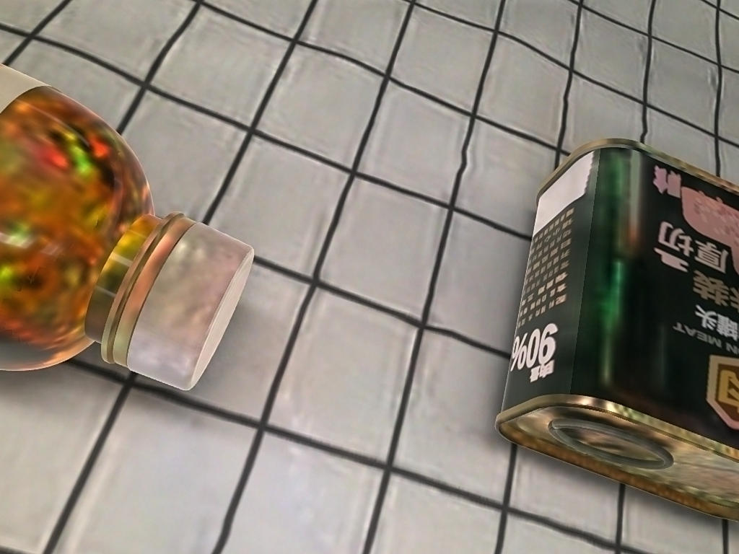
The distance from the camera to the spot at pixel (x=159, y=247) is one hundred thirty millimetres.
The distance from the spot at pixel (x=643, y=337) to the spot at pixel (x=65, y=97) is one hundred fifty-one millimetres.
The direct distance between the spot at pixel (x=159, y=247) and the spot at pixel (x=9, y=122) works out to thirty-eight millimetres.
